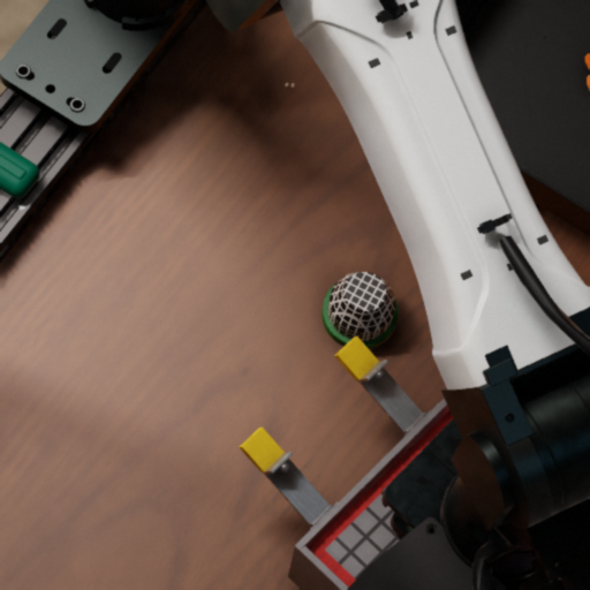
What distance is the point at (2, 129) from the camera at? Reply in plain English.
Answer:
About 4.2 feet from the camera.
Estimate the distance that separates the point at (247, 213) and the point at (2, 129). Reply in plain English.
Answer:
About 0.5 feet, straight-line.
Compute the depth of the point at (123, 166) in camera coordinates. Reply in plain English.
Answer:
4.3 feet from the camera.
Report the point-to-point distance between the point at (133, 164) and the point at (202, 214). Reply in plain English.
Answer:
Roughly 0.2 feet.
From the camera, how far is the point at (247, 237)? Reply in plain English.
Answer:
The depth is 4.2 feet.
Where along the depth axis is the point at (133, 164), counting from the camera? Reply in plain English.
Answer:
It's roughly 4.3 feet from the lens.
